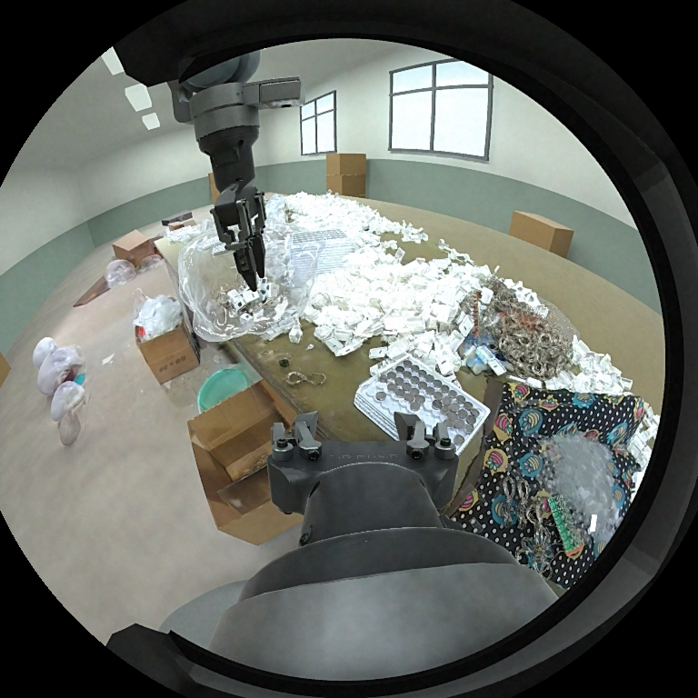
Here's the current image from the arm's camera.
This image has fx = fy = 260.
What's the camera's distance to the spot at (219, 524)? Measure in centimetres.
50.4 centimeters
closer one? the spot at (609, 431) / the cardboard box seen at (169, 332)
the spot at (609, 431)
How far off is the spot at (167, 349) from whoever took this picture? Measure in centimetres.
119.2 centimeters
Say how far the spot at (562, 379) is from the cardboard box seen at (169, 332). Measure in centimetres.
153.5 centimeters
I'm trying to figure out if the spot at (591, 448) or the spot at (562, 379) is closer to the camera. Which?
the spot at (591, 448)
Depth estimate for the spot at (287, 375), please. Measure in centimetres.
33.6 centimeters
